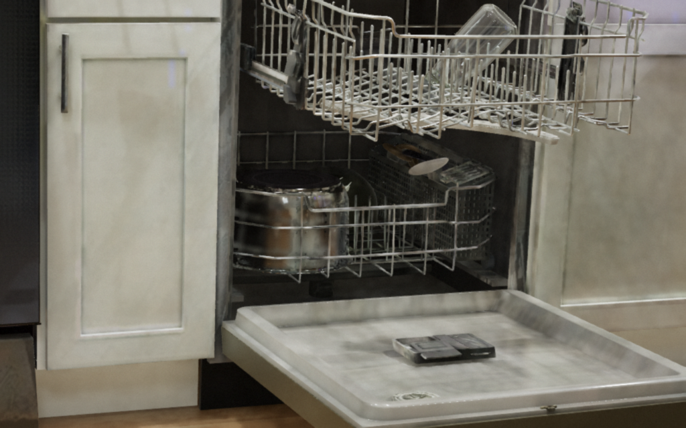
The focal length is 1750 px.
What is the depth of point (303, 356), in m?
2.74
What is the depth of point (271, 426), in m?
3.07
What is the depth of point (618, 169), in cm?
327.3
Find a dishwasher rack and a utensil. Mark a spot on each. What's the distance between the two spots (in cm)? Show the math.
Dishwasher rack: at (295, 64), depth ≈ 276.8 cm
Utensil: at (423, 166), depth ≈ 332.3 cm
Gap across the image ≈ 27.1 cm
Depth gap = 332.3 − 276.8 = 55.5 cm
Total distance = √(gap across the image² + depth gap²) = √(27.1² + 55.5²) = 61.8 cm
